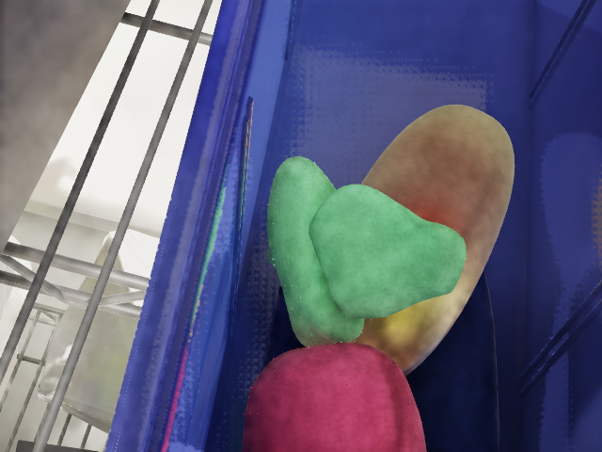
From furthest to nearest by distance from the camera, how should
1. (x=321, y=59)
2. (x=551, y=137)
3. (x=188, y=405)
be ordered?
(x=321, y=59) → (x=551, y=137) → (x=188, y=405)

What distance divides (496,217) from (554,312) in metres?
0.04

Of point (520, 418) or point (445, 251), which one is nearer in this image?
point (445, 251)

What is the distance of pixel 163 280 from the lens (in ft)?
0.67

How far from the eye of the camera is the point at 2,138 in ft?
0.96

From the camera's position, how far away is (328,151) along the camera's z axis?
39.1 centimetres

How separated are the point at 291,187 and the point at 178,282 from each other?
55 mm

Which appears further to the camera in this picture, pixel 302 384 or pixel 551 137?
pixel 551 137

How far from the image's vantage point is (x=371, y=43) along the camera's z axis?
42.3cm

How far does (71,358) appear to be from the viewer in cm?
33.6

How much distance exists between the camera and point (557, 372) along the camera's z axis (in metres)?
0.32

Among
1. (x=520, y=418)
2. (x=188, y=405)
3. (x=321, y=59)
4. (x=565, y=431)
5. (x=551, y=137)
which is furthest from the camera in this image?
(x=321, y=59)

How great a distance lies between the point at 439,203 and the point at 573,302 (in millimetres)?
52

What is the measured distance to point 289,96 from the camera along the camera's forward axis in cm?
40.3

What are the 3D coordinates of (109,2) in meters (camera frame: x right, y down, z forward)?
(-0.066, -0.077, 0.368)

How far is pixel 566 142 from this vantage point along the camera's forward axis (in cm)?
36.0

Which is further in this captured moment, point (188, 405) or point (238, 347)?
point (238, 347)

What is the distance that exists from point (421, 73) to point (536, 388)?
5.56 inches

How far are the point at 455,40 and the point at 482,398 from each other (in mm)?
173

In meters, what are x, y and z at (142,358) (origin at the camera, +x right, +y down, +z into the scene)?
(-0.029, 0.024, 0.194)

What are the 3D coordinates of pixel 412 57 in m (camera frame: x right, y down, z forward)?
(0.044, -0.067, 0.422)

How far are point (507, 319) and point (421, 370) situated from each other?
6.2cm

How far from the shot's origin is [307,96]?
404 millimetres
